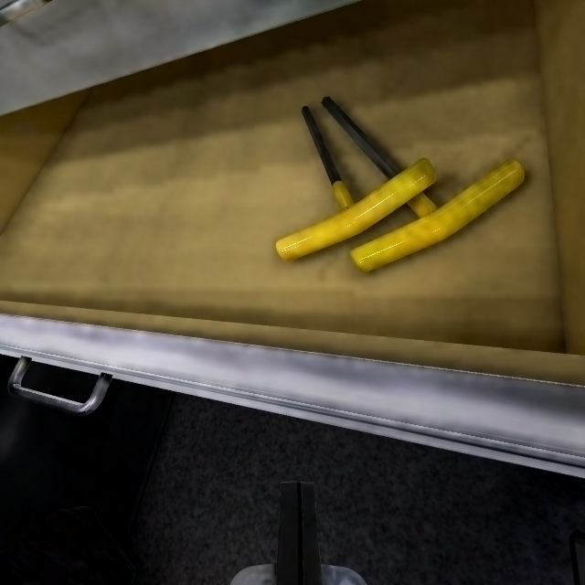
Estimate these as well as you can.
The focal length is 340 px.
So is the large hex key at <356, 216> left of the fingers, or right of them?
right
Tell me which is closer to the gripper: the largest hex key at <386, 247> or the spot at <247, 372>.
spot at <247, 372>
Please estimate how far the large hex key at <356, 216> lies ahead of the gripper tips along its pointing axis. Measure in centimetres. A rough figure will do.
16
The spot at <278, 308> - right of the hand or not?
No.
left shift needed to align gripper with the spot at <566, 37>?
No.
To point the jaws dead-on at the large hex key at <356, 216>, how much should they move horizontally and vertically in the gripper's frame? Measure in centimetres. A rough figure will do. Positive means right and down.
5, -9
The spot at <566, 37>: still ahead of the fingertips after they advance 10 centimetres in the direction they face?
Yes.
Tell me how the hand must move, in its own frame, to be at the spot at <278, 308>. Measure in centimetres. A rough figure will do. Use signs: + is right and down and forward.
-1, -2, 16
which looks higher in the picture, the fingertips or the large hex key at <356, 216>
The large hex key at <356, 216>.
